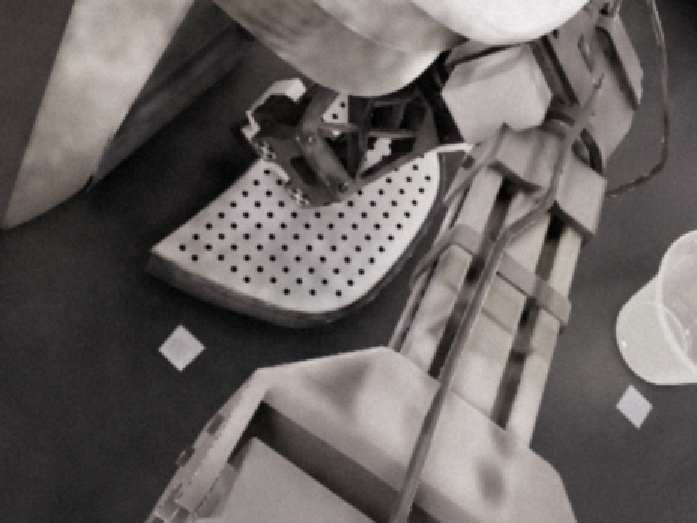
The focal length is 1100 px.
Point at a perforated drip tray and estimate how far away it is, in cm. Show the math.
Pixel: (262, 283)
Opposite edges: (165, 237), (417, 232)
Apparent span = √((417 − 165)² + (237 − 232)²) = 252 px
True span ≈ 13.8 cm
Distance = focal length × true span ÷ apparent span = 1100 × 13.8 ÷ 252 = 60.2 cm
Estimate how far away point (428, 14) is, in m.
0.34
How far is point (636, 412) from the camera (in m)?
0.66
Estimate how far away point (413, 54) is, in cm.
39.8
